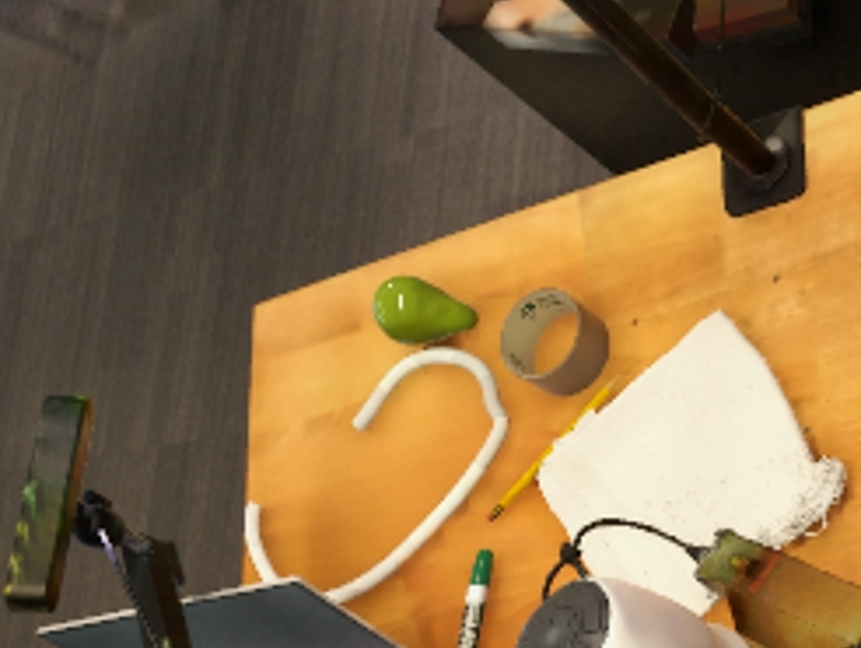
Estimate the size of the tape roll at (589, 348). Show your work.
Actual size ≈ 10.1 cm
Edges: (516, 304), (593, 381)
Size in the image = sqrt((593 - 516)^2 + (381 - 304)^2) = 109 px
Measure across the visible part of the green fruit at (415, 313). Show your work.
Actual size ≈ 8.1 cm
Edges: (374, 293), (453, 332)
Size in the image = sqrt((453 - 374)^2 + (332 - 293)^2) = 88 px
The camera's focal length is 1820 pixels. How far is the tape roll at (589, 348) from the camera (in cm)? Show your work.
Distance = focal length * actual size / size in the image = 1820 * 10.1 / 109 = 168.6 cm
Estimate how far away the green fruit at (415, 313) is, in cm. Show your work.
Distance = focal length * actual size / size in the image = 1820 * 8.1 / 88 = 167.5 cm
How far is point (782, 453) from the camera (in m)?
1.459
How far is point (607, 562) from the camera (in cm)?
154.0
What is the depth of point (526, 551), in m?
1.600
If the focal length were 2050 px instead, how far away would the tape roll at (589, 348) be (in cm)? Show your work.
Distance = focal length * actual size / size in the image = 2050 * 10.1 / 109 = 190.0 cm
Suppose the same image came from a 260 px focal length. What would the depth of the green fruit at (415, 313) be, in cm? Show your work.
Distance = focal length * actual size / size in the image = 260 * 8.1 / 88 = 23.9 cm
